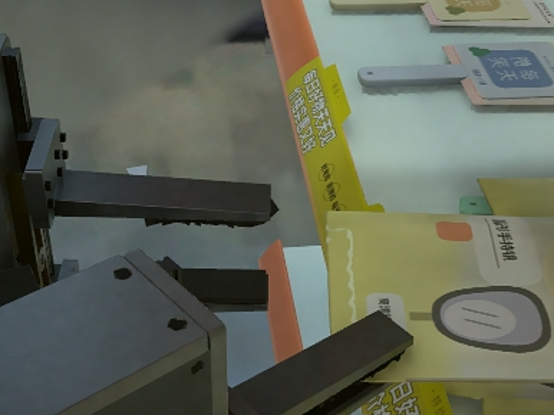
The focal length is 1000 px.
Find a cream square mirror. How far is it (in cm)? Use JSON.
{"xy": [527, 5], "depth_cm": 88.7}
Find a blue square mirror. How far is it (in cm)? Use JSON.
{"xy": [540, 81], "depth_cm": 77.9}
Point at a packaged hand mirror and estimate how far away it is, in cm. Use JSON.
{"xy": [534, 332], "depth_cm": 40.1}
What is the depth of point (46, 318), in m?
0.269
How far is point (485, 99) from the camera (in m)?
0.752
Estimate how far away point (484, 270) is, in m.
0.429
